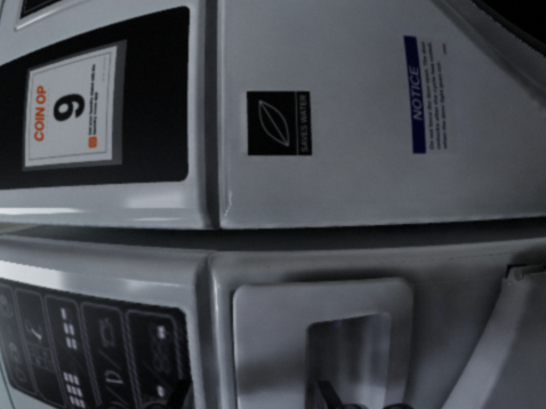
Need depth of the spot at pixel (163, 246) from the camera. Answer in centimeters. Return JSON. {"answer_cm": 22.2}
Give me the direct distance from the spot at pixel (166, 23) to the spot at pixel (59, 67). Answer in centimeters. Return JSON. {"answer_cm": 9.0}
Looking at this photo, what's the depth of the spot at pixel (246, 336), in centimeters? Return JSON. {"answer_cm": 16.6}
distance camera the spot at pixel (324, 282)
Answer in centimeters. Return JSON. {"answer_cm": 16.6}
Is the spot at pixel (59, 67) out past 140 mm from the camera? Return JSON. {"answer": true}
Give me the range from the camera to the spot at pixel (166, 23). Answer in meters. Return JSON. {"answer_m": 0.185}
